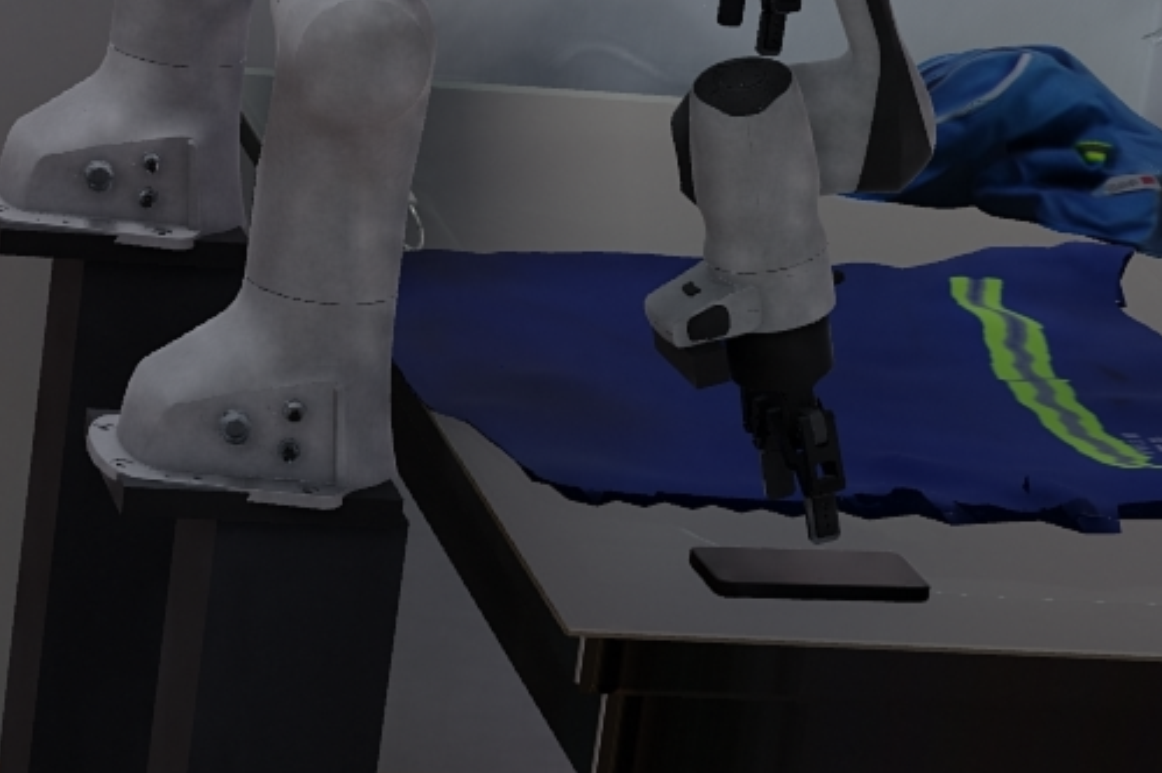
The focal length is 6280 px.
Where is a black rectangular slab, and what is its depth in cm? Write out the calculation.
Position in the image: (888, 585)
Opposite edges: (696, 571), (924, 577)
Apparent span = sqrt((924 - 696)**2 + (577 - 571)**2) = 228 px
True span ~ 16.7 cm
Depth = focal length * true span / apparent span = 6280 * 16.7 / 228 = 460.0 cm
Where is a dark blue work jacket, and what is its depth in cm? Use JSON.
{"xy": [1042, 369], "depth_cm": 505.4}
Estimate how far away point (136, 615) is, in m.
5.15
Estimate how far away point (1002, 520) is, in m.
4.71
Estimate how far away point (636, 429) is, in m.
4.76
